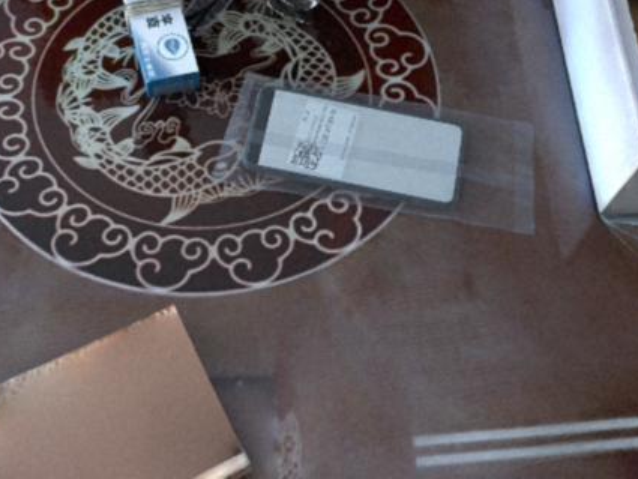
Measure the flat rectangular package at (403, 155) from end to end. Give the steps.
Actual size ≈ 24.3 cm
Edges: (228, 126), (532, 177)
Size in the image = √((532 − 228)² + (177 − 126)²) = 308 px
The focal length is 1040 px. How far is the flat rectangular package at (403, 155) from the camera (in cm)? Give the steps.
Distance = focal length × actual size / size in the image = 1040 × 24.3 / 308 = 82.1 cm
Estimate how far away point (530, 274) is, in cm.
79.1
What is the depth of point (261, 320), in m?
0.759
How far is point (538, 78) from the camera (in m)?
0.872
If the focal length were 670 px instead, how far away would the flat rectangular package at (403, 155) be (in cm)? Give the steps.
Distance = focal length × actual size / size in the image = 670 × 24.3 / 308 = 52.9 cm
